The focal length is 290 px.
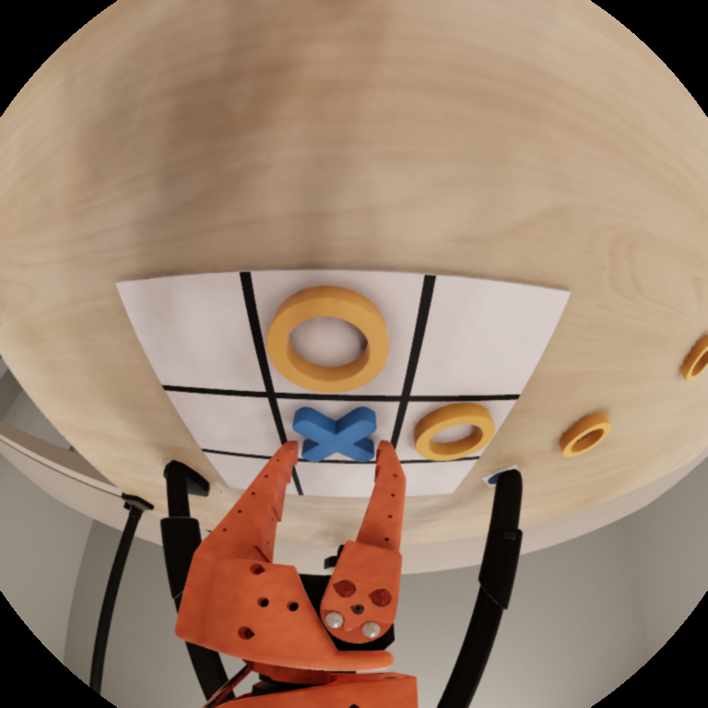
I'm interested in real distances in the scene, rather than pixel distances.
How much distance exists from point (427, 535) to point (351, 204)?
1.199ft

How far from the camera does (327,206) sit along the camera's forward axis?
0.251 ft

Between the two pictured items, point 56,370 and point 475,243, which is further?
point 56,370

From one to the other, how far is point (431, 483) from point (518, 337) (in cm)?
13.1

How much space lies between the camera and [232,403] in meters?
0.131

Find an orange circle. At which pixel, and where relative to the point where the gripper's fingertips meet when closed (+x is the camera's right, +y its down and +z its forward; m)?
[478,439], offset (0.076, 0.002, 0.001)

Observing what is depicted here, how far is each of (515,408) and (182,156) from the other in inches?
7.07

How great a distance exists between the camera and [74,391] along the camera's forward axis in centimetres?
13.7

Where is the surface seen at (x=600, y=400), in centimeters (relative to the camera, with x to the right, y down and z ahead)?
(15.6, 3.0, 13.8)

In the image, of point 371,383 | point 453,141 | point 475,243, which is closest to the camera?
point 453,141

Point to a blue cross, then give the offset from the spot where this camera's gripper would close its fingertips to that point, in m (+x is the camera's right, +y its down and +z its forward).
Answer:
(364,424), offset (0.016, -0.012, -0.012)

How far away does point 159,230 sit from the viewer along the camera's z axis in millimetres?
78

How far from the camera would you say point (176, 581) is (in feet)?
0.394

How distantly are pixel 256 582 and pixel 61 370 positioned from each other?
0.184 meters

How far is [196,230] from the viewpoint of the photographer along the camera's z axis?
0.259ft

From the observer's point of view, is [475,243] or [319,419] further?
[319,419]

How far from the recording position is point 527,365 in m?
0.114

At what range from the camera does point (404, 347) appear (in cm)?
10.8

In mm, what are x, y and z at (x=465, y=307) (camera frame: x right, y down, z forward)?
(38, -16, 96)
